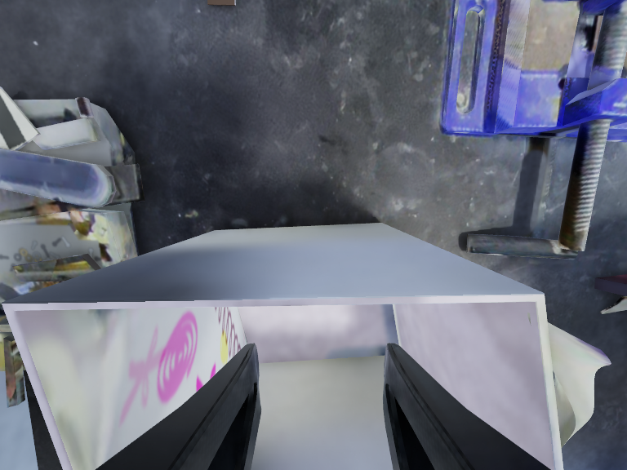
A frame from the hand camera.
<question>From the TCP, which is closer: pixel (385, 237) or the white block located at (70, 130)?</question>
<answer>pixel (385, 237)</answer>
<question>From the TCP, which is closer: pixel (464, 22) or pixel (566, 209)?</question>
<answer>pixel (566, 209)</answer>
<question>How far laterally do the gripper fingers have to travel to be aligned with the blue-purple rounded bar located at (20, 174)? Report lengths in inches. Round it. Digits only. Use signs: + is right.</question>
<answer>-8</answer>
